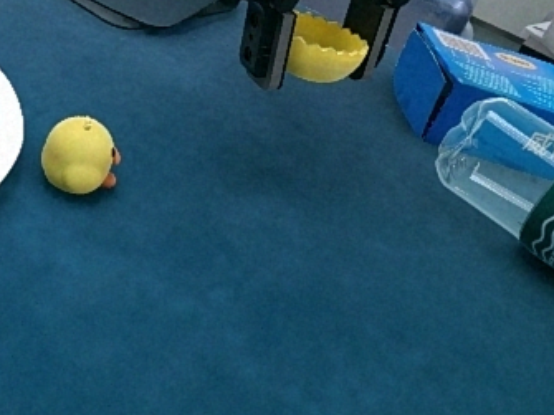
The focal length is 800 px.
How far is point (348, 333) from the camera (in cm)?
32.7
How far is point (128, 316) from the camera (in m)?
0.29
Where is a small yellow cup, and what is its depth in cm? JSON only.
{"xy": [316, 63], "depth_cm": 34.3}
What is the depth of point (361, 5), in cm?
36.6
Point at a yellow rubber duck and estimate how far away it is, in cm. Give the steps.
Location: (90, 151)
Endpoints: (69, 117), (89, 191)
Apparent span = √((89 - 69)² + (191 - 117)²) = 77 px
Physical span ≈ 3.2 cm
Distance = focal length · physical span / apparent span = 800 · 3.2 / 77 = 33.2 cm
